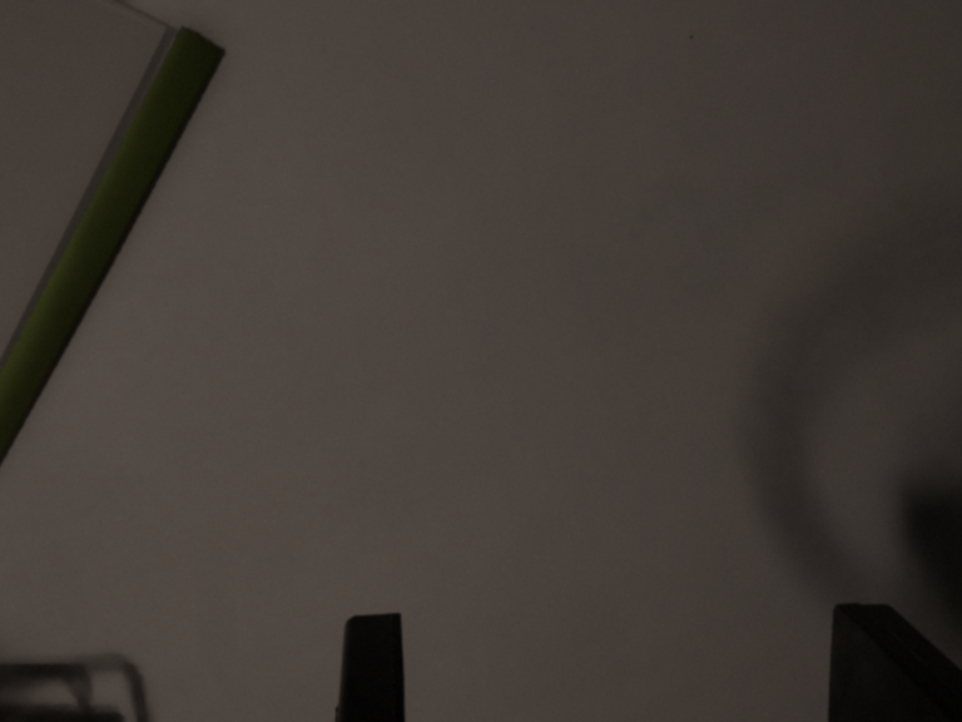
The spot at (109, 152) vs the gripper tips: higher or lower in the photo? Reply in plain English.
The spot at (109, 152) is higher in the photo.
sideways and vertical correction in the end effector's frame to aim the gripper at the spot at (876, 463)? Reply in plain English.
It's 12.8 cm right and 3.7 cm down.
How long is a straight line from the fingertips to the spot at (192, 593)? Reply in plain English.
27.2 cm.
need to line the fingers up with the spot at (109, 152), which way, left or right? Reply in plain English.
left
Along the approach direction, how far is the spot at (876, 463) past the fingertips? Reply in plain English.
About 23.0 cm, forward only.
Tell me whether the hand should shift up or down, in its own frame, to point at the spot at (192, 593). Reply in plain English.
Move the gripper down.
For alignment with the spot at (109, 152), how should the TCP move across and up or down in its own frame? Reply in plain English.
Move 11.2 cm left and 6.2 cm up.
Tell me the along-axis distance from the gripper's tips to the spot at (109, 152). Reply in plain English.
Something like 21.7 cm.
